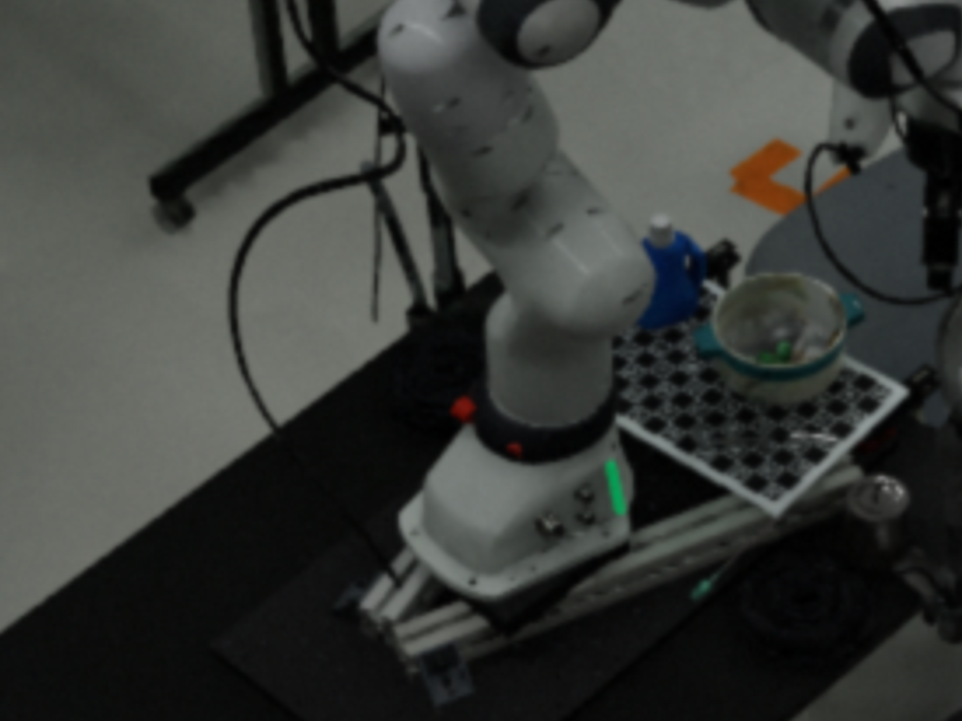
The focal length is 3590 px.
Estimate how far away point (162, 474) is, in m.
4.539
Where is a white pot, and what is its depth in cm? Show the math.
Pixel: (771, 299)
Edges: (714, 306), (842, 365)
Apparent size = sqrt((842 - 714)^2 + (365 - 306)^2) = 141 px
Real size: about 13.3 cm
Distance from the camera = focal length * real size / apparent size = 3590 * 13.3 / 141 = 338.6 cm
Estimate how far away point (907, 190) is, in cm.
394.6
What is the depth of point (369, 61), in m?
5.034
